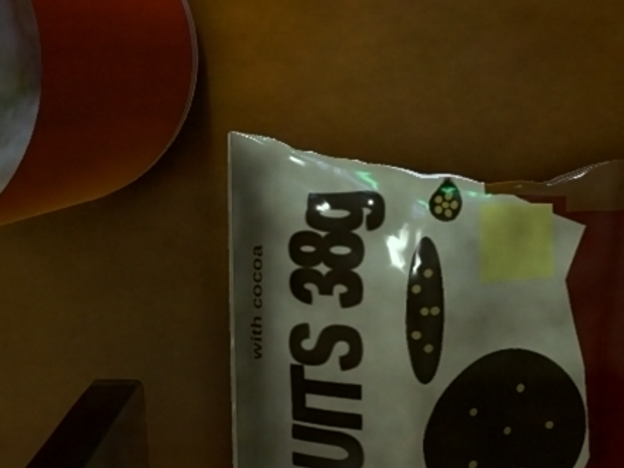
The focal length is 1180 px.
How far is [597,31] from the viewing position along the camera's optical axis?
0.630 ft

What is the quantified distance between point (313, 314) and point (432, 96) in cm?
4.6

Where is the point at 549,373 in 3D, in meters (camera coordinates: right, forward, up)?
(0.037, 0.181, -0.022)

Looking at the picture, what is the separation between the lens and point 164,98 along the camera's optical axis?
19.9 cm

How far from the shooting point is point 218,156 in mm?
215

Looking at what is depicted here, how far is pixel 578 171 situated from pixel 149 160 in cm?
7.4

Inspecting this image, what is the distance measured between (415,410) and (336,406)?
0.51 inches

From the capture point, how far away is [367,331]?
0.579ft

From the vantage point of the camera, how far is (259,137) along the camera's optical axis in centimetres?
18.6

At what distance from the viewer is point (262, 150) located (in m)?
0.18

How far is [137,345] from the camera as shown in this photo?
226 millimetres

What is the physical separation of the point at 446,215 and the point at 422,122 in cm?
3.0

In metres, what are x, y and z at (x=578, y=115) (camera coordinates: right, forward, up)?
(0.045, 0.195, 0.020)

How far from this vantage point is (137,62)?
0.19m

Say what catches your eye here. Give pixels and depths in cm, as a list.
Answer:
- snack packet (454, 328): 17.5 cm
